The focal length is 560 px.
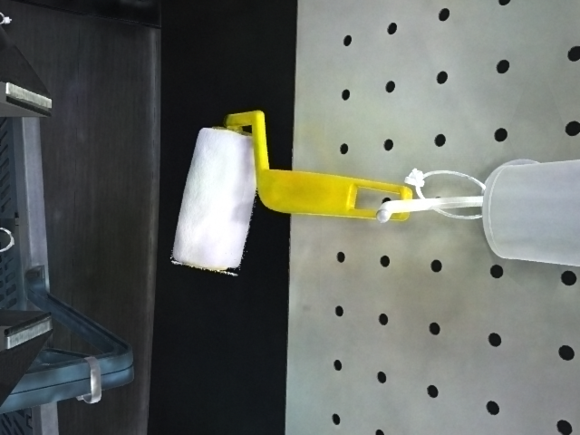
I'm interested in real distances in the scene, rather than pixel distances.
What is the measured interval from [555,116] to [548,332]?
0.085 metres

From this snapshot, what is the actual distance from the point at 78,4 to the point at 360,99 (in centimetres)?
33.3

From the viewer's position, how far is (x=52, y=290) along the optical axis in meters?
0.496

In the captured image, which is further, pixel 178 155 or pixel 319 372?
pixel 178 155

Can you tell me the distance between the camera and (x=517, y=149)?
9.18 inches

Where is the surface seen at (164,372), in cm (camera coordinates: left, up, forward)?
(12.2, -15.0, 54.4)

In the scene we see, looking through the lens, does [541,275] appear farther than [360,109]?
No

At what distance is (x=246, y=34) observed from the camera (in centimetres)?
46.3

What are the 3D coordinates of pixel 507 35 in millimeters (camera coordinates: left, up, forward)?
(-92, 77, 237)

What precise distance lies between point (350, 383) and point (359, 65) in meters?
0.167

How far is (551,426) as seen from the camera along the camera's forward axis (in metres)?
0.221

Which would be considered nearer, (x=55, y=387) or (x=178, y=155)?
(x=55, y=387)

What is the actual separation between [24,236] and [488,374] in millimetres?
273

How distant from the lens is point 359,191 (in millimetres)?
293

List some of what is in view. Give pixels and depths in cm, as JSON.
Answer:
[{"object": "paint roller", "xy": [214, 192], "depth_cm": 31.6}]

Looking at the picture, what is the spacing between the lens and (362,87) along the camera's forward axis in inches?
11.52

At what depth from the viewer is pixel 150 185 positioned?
56.2cm

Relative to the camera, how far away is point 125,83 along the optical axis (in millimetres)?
540
